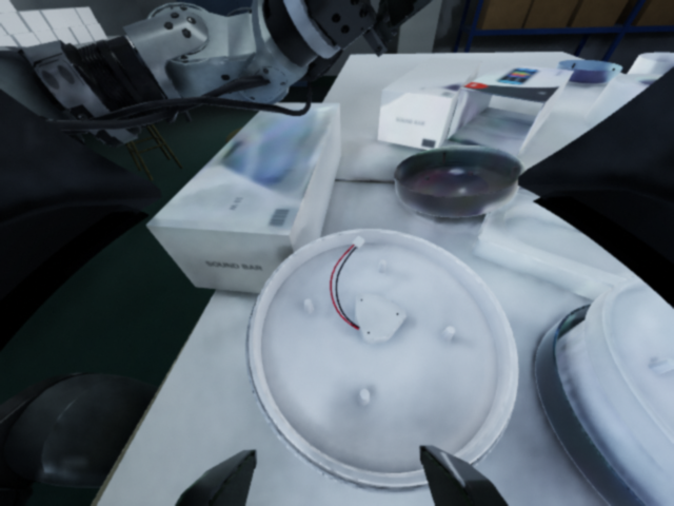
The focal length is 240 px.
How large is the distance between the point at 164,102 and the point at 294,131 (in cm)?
20.0

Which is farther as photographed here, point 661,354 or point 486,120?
point 486,120

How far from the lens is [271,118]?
1.281 feet

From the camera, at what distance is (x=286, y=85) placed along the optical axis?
215mm

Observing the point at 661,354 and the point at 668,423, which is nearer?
the point at 668,423

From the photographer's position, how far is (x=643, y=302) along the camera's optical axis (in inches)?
7.27

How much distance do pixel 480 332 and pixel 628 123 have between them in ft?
0.616

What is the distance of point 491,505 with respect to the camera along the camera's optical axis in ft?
0.172

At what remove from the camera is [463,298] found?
18.5cm

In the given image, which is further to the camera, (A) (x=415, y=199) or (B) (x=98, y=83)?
(A) (x=415, y=199)

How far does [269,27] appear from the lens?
17.8 centimetres

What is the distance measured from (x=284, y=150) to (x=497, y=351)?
0.302m

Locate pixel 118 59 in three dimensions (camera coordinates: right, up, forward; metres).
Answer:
(-0.157, 0.139, 0.174)

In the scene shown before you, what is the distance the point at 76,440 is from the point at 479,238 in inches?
18.33

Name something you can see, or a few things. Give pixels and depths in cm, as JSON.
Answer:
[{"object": "printed box", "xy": [502, 82], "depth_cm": 48.8}, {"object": "dark round bowl", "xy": [449, 168], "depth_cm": 43.0}, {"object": "white carton", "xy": [415, 123], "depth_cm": 49.0}]

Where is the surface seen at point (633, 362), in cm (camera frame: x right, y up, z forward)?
(19.2, -7.0, 15.7)

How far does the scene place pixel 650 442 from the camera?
0.415ft

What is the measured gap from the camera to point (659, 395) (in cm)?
14.4
